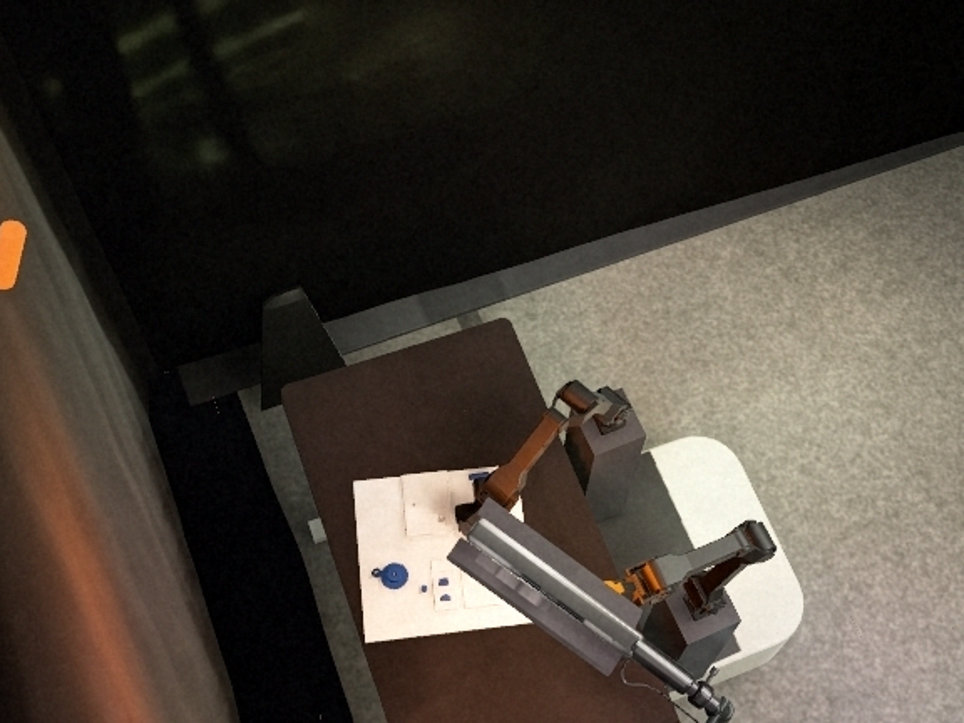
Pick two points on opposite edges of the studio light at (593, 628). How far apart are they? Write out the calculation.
Physical size ≈ 13.9 cm
Edges: (575, 654), (619, 594)
Apparent size = √((619 - 575)² + (654 - 594)²) = 74 px
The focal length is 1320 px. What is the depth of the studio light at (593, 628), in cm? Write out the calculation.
Depth = focal length · physical size / apparent size = 1320 · 13.9 / 74 = 247.9 cm
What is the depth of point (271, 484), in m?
3.97
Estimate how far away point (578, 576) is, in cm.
241.9
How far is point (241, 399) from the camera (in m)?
4.09
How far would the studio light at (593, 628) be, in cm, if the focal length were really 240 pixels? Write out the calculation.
Depth = focal length · physical size / apparent size = 240 · 13.9 / 74 = 45.1 cm
